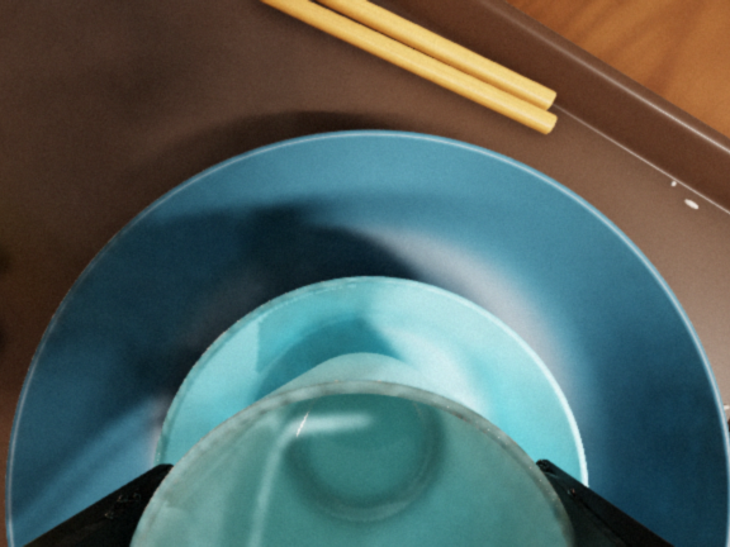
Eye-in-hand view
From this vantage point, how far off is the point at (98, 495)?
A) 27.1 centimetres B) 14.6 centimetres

B)

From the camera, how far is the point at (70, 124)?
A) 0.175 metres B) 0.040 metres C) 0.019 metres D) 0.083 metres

A)

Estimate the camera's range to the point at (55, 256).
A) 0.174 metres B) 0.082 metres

A)

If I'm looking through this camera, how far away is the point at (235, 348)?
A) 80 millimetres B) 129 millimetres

B)

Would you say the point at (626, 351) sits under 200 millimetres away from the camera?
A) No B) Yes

B)

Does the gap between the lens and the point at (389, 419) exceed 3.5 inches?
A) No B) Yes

B)

